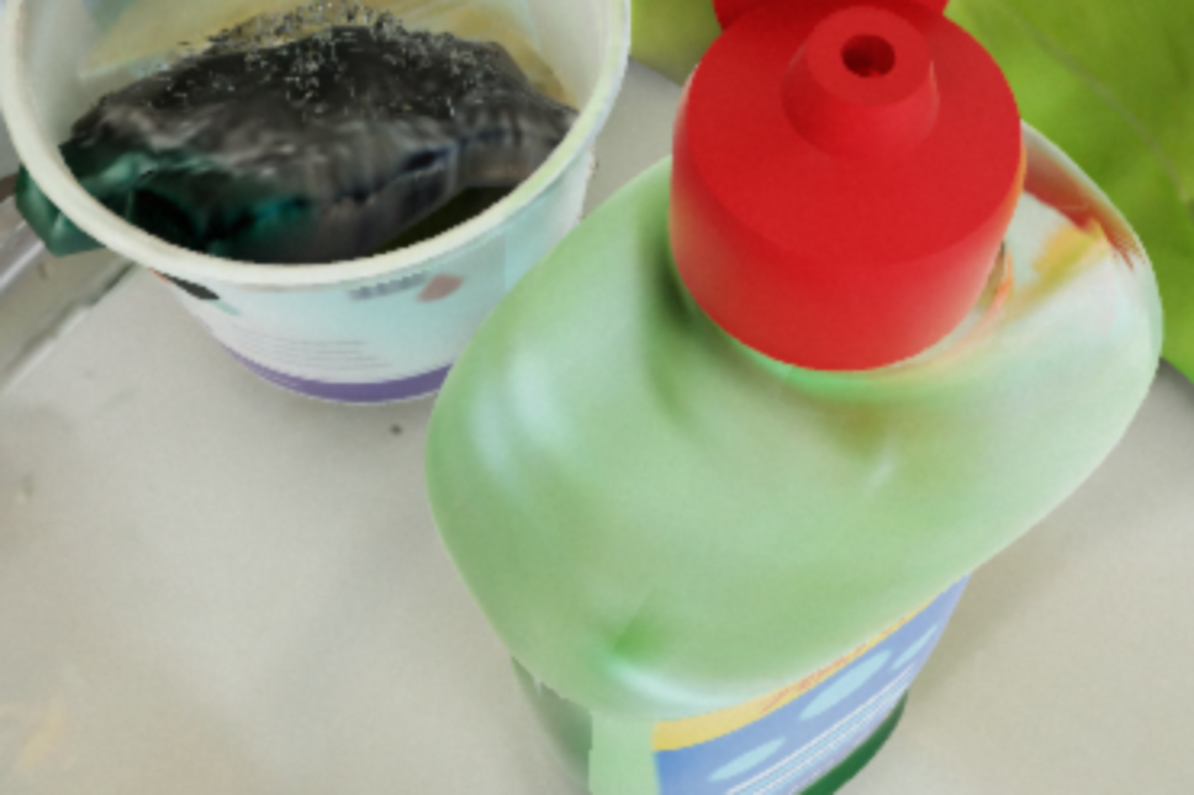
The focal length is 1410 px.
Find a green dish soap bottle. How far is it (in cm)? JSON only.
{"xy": [696, 490], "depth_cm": 12.0}
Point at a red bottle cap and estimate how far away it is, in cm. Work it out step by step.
Pixel: (780, 168)
Endpoints: (676, 107), (1016, 107)
Span in pixels = 1016 - 676 = 340 px
Physical span ≈ 2.6 cm
Distance = focal length × physical span / span in pixels = 1410 × 2.6 / 340 = 10.8 cm
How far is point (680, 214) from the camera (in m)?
0.112
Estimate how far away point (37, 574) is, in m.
0.292
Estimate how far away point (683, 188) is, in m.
0.108
